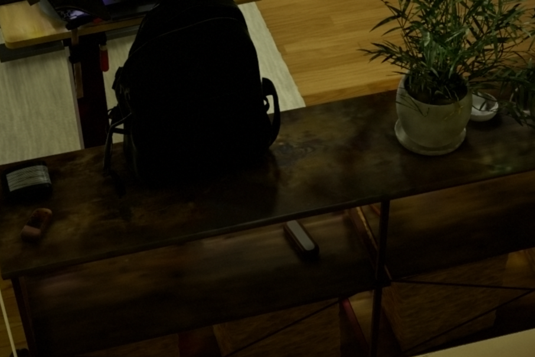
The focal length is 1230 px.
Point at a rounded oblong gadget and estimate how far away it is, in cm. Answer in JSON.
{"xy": [38, 226], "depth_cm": 275.9}
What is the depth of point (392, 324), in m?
3.415
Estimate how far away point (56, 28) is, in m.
3.100
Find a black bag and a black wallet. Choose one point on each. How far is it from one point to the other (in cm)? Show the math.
Black bag: pixel (182, 129), depth ~ 274.3 cm
Black wallet: pixel (27, 175), depth ~ 285.6 cm
Difference in the image plane ~ 38.2 cm
Depth difference = 285.6 - 274.3 = 11.3 cm
Distance = sqrt(difference in the image plane**2 + depth difference**2) = sqrt(38.2**2 + 11.3**2) = 39.8 cm
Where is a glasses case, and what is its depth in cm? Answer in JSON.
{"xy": [299, 241], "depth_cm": 314.6}
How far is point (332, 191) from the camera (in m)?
2.854
